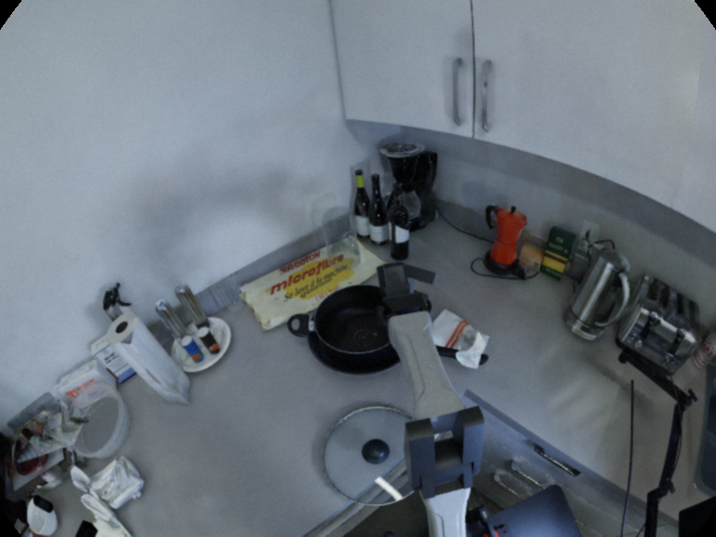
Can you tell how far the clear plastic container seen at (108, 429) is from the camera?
Around 585 mm
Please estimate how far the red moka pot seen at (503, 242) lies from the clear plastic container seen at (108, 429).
Around 1440 mm
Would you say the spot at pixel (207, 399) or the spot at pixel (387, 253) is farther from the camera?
The spot at pixel (387, 253)
